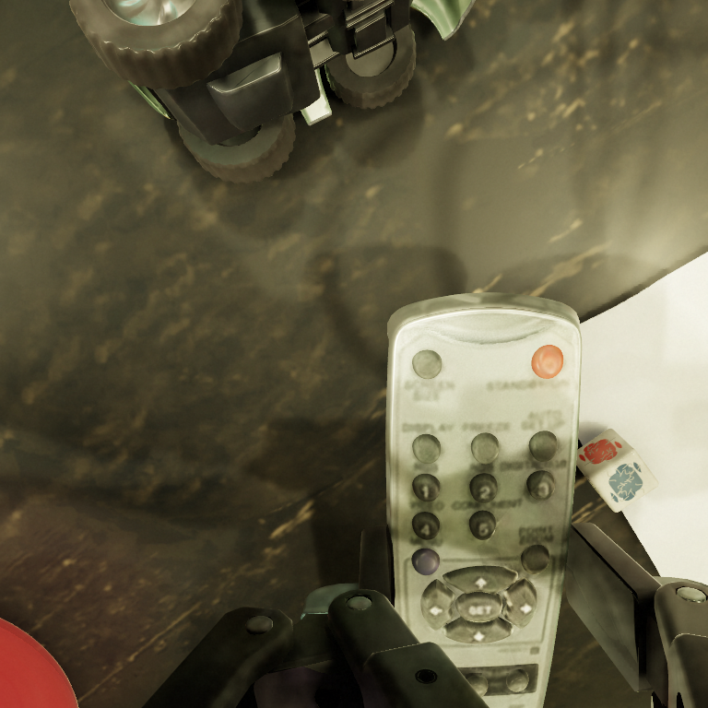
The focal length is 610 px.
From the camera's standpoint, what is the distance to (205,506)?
0.20 metres

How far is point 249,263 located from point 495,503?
0.10 meters

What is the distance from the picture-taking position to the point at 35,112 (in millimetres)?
164

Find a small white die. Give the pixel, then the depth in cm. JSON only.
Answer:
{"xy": [629, 470], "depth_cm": 18.0}

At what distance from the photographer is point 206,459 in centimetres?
19.7

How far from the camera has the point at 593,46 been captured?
0.536ft

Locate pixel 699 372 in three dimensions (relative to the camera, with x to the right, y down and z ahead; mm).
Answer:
(107, 6, 190)

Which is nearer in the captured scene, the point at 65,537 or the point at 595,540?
the point at 595,540

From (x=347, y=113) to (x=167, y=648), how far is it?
0.19 metres

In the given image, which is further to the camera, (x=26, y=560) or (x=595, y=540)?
(x=26, y=560)

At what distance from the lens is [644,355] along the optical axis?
187 millimetres

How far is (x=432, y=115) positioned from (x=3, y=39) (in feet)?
0.38

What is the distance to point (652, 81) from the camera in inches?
6.55

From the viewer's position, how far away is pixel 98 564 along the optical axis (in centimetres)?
20.7

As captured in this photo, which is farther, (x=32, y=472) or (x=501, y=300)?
(x=32, y=472)

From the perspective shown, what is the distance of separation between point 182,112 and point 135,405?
0.10 m

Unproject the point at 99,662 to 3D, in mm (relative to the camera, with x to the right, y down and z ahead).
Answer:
(-92, 111, 219)

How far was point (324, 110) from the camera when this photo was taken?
157 mm
